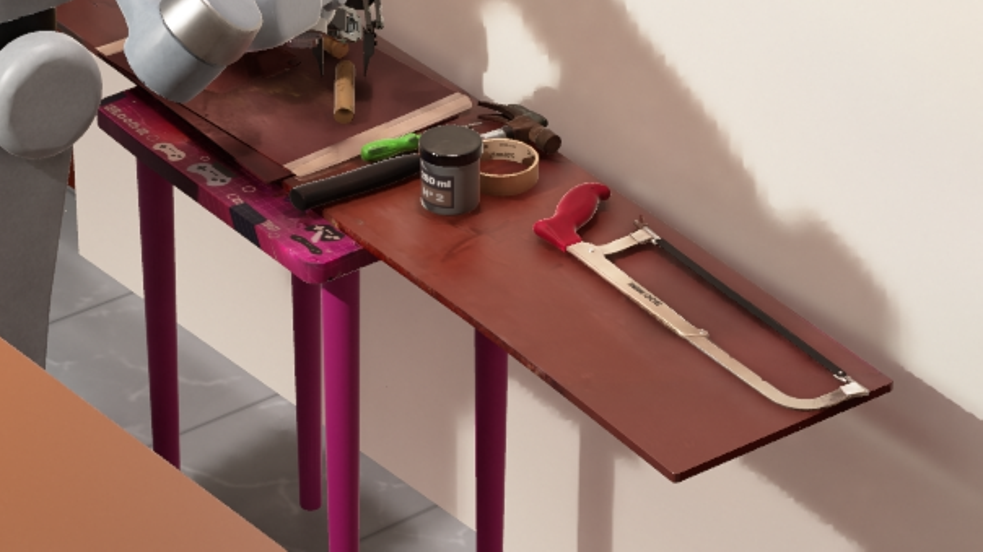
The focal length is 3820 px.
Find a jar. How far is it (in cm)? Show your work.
Pixel: (458, 183)
Edge pixels: (421, 187), (480, 187)
Size in the image = 480 - 421 = 59 px
Physical size ≈ 6.5 cm
Depth = focal length × physical size / size in the image = 3820 × 6.5 / 59 = 420.8 cm
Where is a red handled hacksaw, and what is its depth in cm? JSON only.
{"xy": [565, 238], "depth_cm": 420.7}
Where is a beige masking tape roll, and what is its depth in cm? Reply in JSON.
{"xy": [524, 181], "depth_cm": 432.1}
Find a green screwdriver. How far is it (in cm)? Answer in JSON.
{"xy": [370, 152], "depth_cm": 437.6}
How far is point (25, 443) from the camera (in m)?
2.97
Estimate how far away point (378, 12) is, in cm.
444.2
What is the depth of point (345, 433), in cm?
440.2
